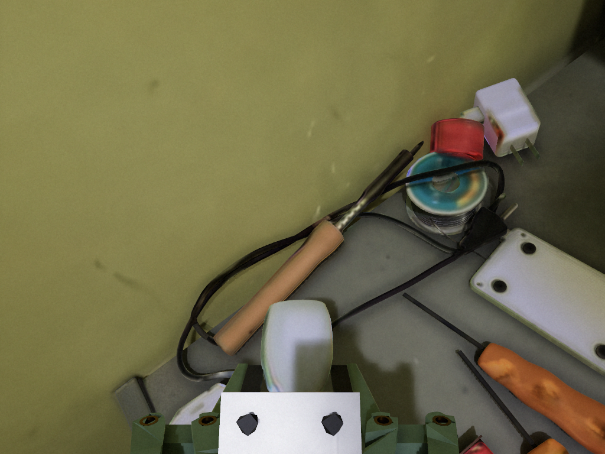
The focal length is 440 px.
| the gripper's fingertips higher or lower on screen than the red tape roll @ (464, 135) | Lower. |
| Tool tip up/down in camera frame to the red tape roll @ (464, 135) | Up. |
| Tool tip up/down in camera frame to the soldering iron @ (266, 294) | Up. |
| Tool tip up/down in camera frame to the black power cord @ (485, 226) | Up. |
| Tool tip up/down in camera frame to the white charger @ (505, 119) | Up. |
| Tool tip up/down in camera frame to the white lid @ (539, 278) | Up. |
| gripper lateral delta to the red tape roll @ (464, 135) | 11.9 cm right. |
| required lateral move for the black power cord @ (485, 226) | Right. |
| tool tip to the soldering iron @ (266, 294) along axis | 10.4 cm. |
